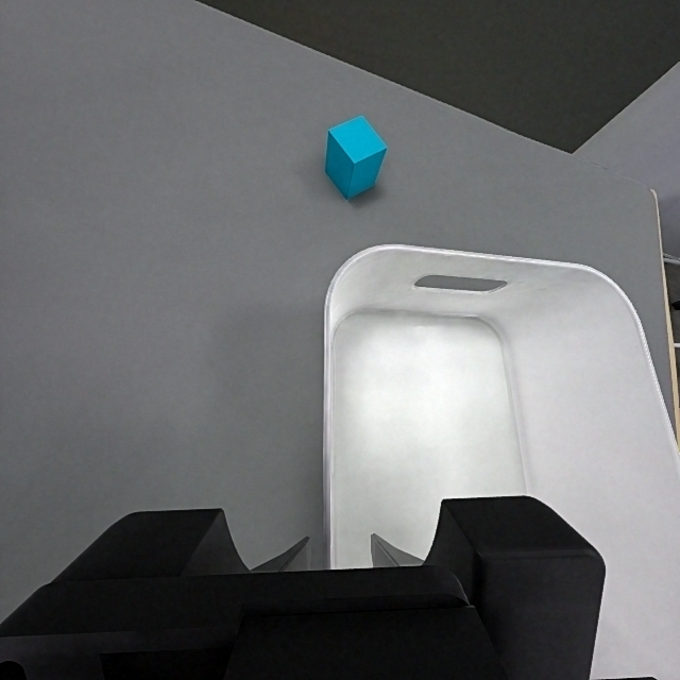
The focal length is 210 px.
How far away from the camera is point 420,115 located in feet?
0.865

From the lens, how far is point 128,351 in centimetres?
16.9

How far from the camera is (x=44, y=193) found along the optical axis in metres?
0.180

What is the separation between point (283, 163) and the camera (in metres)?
0.221

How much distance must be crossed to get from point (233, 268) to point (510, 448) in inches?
12.24

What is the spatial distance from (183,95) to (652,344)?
600 millimetres

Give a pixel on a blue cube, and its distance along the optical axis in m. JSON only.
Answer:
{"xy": [345, 168], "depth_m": 0.198}

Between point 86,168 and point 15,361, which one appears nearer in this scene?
point 15,361

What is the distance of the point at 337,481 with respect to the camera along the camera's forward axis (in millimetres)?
173

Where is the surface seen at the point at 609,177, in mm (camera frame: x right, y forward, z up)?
(380, 299, 229)

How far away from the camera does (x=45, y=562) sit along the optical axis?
0.140 metres

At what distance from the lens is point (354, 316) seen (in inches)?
7.90

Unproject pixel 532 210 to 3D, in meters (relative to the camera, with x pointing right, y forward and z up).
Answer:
(0.241, 0.265, 0.162)

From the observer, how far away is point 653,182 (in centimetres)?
99.6

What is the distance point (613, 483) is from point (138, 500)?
1.101 feet

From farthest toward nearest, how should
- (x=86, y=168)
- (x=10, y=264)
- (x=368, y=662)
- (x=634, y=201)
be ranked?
1. (x=634, y=201)
2. (x=86, y=168)
3. (x=10, y=264)
4. (x=368, y=662)

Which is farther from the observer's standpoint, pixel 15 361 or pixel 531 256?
pixel 531 256

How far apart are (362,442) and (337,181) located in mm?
255
